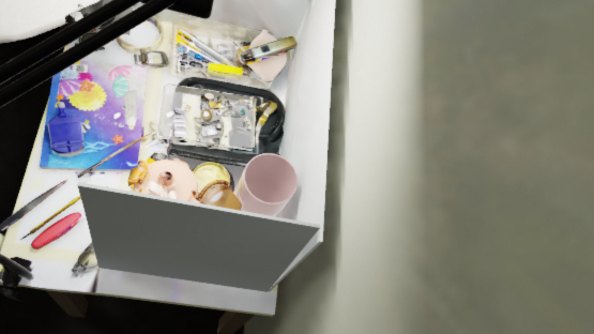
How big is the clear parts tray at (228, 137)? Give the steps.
Physical size ≈ 17.1 cm
Opposite edges: (160, 110), (255, 123)
Size in the image = sqrt((255 - 160)^2 + (123 - 110)^2) = 96 px
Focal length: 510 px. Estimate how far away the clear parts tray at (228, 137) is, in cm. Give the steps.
Depth = focal length * physical size / size in the image = 510 * 17.1 / 96 = 90.8 cm
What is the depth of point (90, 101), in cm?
89.0
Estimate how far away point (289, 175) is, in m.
0.753
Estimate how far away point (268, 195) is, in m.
0.831
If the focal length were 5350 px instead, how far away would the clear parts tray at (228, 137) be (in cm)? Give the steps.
Depth = focal length * physical size / size in the image = 5350 * 17.1 / 96 = 953.0 cm
